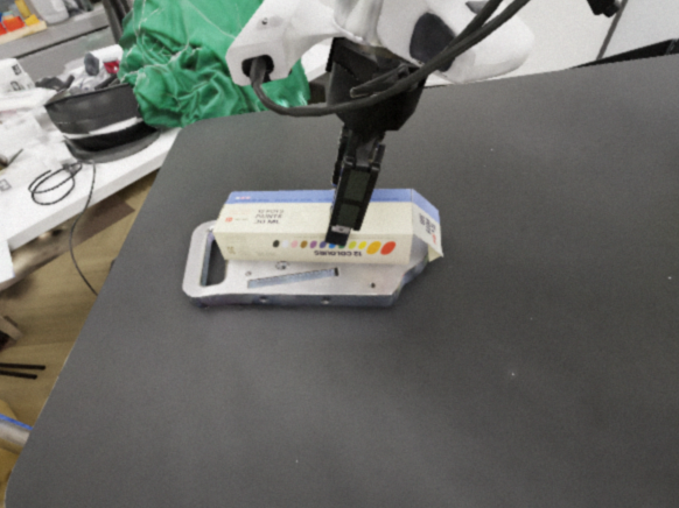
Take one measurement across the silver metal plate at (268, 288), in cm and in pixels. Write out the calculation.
Real span ≈ 26.6 cm
Opposite edges: (186, 263), (427, 263)
Apparent span = 427 - 186 = 241 px
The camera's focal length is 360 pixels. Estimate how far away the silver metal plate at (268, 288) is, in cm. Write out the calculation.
Distance from the camera = focal length * real span / apparent span = 360 * 26.6 / 241 = 39.7 cm
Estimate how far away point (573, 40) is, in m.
1.079
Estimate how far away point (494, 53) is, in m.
0.193
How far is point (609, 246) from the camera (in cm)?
37.1
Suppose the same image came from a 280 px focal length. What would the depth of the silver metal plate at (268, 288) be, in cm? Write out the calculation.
Distance from the camera = focal length * real span / apparent span = 280 * 26.6 / 241 = 30.9 cm
